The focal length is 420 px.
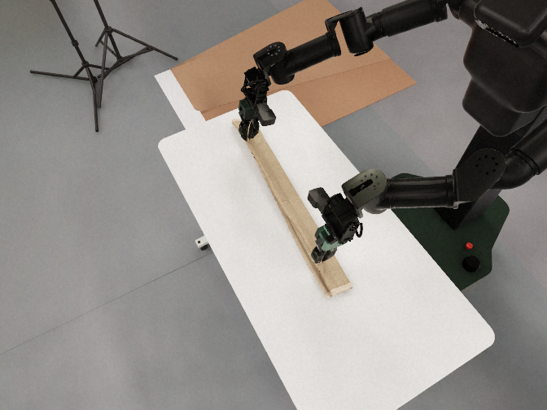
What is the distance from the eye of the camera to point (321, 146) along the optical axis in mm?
1591

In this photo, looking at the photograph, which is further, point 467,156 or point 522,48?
point 467,156

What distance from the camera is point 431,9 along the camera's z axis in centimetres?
115.6

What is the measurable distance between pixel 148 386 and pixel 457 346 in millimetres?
1358

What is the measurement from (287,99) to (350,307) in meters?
0.898

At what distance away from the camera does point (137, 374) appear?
1924mm

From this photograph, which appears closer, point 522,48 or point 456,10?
point 522,48

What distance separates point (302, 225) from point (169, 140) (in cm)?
64.3

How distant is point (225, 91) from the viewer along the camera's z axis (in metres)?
2.851

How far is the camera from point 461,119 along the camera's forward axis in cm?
266.6

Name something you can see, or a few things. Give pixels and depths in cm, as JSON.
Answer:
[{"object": "long brown towel", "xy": [330, 273], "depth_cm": 128.6}]

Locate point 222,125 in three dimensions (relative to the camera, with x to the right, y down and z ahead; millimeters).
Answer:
(-203, -316, 1656)

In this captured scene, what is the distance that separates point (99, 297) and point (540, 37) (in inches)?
81.71

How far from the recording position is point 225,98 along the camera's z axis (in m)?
2.818

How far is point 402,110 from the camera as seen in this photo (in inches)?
107.14

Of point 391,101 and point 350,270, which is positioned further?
point 391,101

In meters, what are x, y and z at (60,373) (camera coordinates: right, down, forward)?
(-0.983, 0.779, 1.934)

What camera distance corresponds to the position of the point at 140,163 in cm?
255.5
